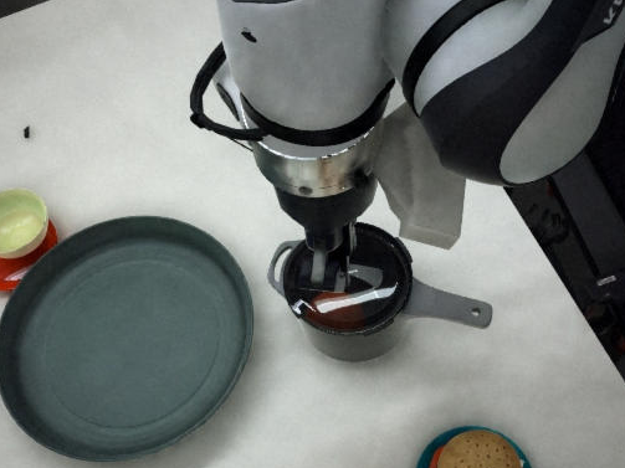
| viewer distance to the point at 439,296 | 75.4 centimetres. |
| range to the black pot @ 431,298 | 75.4 centimetres. |
| sensor-to-point at 605,175 distance | 87.1 centimetres. |
